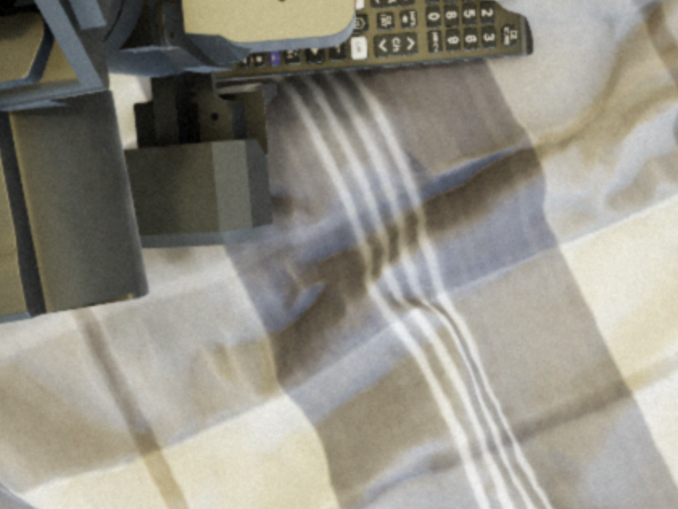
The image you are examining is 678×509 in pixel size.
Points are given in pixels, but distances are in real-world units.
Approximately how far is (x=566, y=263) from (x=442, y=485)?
0.12 m

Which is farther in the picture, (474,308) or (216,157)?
(474,308)

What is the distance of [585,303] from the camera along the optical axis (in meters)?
0.45

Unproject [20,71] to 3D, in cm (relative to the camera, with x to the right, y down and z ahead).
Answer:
(-7.5, -4.3, 21.7)

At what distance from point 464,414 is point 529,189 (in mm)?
110

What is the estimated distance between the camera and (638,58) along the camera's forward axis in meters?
0.44

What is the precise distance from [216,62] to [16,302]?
12.6 centimetres

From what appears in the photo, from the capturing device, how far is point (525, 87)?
0.45 metres

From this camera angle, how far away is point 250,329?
1.516 feet

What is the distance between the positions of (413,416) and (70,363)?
0.17 meters

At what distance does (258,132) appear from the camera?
0.36 m

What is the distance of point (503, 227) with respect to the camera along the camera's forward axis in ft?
1.45

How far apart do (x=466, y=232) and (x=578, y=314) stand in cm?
7.2

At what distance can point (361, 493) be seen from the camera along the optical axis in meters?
0.42

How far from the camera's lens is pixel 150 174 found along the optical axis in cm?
34.8

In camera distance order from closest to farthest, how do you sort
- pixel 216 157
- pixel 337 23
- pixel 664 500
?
pixel 337 23, pixel 216 157, pixel 664 500

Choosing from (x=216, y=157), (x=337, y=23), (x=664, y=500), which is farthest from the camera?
(x=664, y=500)

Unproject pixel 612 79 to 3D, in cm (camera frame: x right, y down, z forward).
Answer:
(13.4, -8.6, 45.0)

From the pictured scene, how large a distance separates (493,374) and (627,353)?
0.07m

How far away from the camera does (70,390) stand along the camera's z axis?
1.504 feet

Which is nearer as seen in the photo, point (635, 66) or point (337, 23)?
point (337, 23)

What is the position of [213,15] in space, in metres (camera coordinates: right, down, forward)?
(-0.041, -0.078, 0.300)

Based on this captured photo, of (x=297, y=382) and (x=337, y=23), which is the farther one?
(x=297, y=382)
